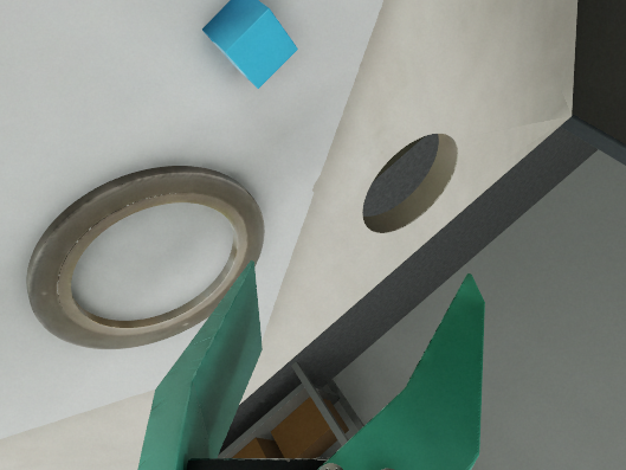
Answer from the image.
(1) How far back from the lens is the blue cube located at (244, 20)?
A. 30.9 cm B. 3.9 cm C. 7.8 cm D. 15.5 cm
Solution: D.
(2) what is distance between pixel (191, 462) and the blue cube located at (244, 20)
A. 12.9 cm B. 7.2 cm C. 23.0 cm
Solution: A.
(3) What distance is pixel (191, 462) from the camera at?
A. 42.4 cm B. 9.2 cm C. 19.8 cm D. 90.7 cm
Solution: B.
